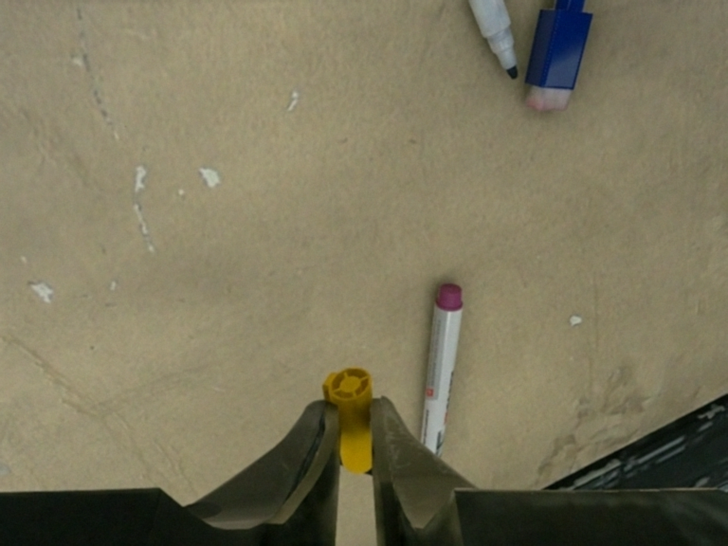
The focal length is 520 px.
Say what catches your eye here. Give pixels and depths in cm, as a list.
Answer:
- short white pen [492, 10]: 15.6 cm
- blue pen cap [543, 71]: 16.5 cm

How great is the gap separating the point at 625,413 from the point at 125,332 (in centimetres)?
23.9

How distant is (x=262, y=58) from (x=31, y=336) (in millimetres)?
127

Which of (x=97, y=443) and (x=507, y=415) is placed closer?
(x=97, y=443)

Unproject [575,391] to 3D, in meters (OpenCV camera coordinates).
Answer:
(0.102, 0.057, 0.250)

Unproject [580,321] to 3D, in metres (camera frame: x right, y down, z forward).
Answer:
(0.097, 0.022, 0.231)

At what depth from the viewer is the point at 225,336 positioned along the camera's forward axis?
200mm

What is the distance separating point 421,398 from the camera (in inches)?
9.20

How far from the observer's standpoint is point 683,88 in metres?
0.190

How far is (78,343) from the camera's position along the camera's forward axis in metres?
0.190

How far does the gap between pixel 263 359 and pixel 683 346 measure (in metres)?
0.200

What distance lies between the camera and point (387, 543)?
0.074 metres

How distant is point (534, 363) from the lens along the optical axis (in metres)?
0.237

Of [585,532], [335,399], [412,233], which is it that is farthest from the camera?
[412,233]

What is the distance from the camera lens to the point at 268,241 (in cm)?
18.6

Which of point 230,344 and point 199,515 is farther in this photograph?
point 230,344

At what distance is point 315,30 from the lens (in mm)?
158

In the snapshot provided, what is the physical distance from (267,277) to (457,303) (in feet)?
0.240
